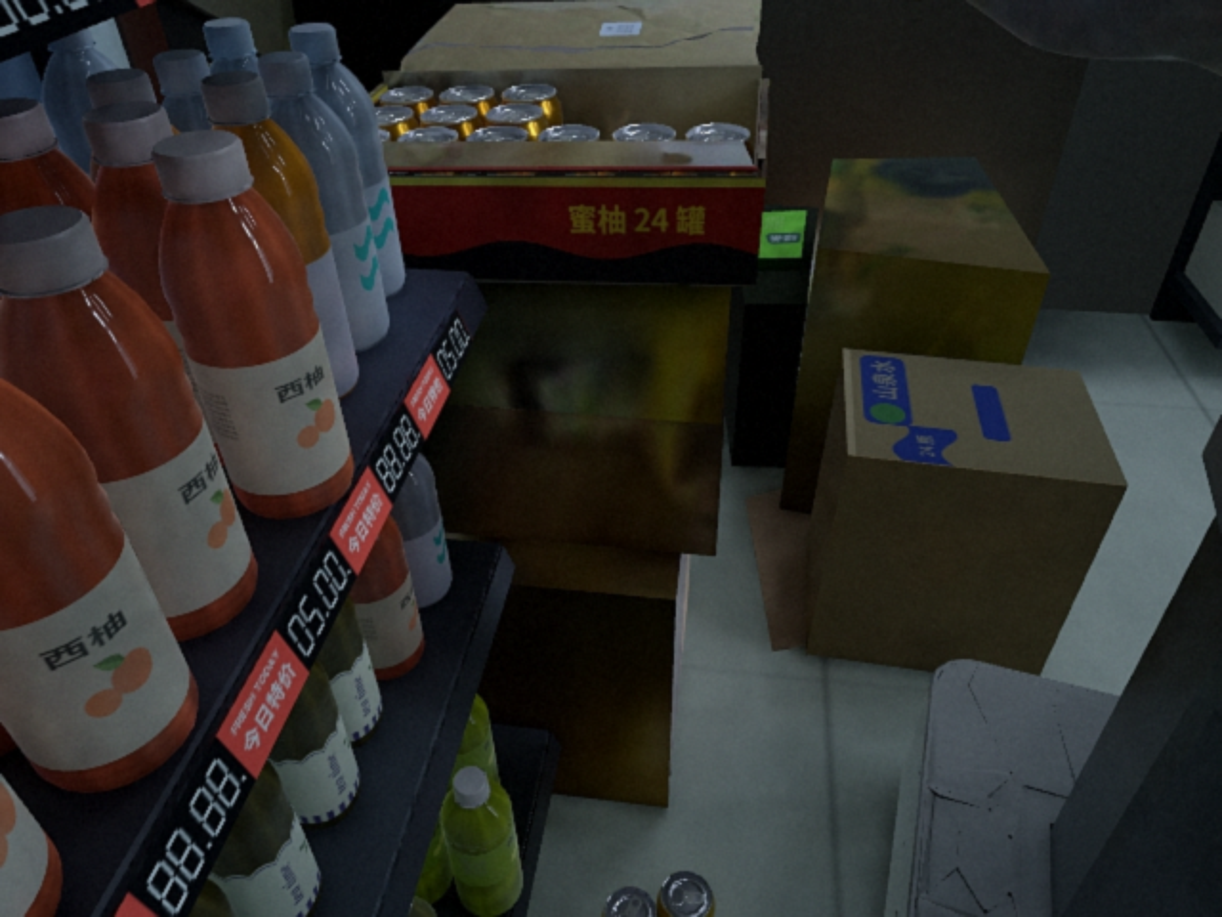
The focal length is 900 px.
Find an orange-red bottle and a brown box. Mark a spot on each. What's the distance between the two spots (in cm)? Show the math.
Orange-red bottle: at (262, 354), depth ~ 43.0 cm
Brown box: at (902, 526), depth ~ 117.7 cm
Gap across the image ~ 56.5 cm
Depth gap = 117.7 - 43.0 = 74.7 cm
Distance = sqrt(gap across the image**2 + depth gap**2) = sqrt(56.5**2 + 74.7**2) = 93.7 cm
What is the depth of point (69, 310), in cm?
33.2
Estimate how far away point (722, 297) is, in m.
0.793
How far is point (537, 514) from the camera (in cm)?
98.6
